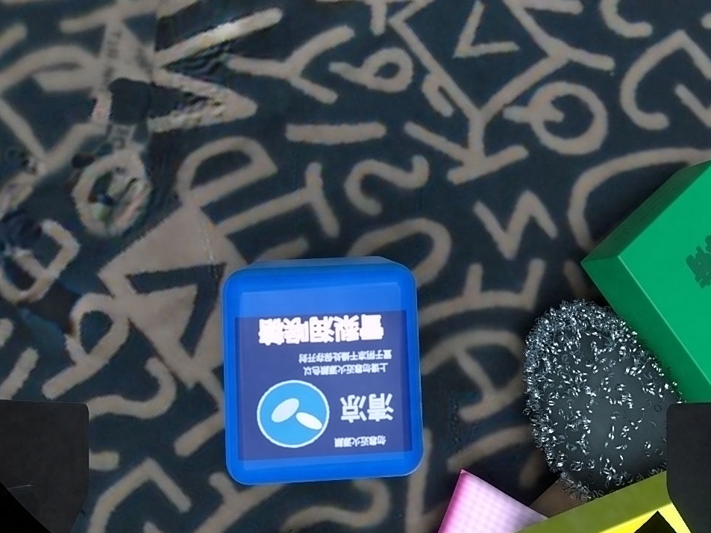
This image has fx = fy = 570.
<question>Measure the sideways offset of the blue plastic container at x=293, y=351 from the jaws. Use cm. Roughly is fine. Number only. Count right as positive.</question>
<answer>-2</answer>
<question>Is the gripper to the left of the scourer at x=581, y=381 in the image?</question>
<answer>yes</answer>
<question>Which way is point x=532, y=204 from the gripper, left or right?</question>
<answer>right</answer>
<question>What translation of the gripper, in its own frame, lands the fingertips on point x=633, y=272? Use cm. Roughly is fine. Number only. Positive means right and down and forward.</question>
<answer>[+8, -2, +9]</answer>
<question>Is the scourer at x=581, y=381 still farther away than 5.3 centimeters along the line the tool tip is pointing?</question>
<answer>yes</answer>
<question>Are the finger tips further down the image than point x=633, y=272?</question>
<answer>yes</answer>
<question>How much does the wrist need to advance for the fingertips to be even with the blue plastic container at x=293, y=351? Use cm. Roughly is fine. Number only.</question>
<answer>6</answer>
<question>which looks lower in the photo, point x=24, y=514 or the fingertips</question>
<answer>point x=24, y=514</answer>
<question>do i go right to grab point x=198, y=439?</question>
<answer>no</answer>
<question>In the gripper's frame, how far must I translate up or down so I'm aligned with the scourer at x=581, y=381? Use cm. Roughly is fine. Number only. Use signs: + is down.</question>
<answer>+2</answer>
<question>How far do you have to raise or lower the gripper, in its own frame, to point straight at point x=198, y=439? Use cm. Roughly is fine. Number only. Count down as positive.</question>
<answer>+5</answer>
